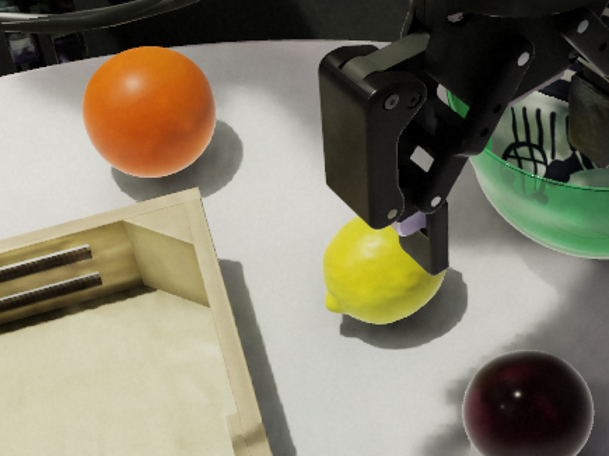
The orange fruit at (137, 127) — how wide is it in reality in mm? Answer in a sentence.
It's about 70 millimeters across.
What distance is the orange fruit at (137, 127) from the camera at in mm? Answer in a sentence.
I'd estimate 623 millimeters.
What distance is the dark purple fruit at (548, 407) from the camera at in mm? Tell me briefly.
Close to 488 millimeters.
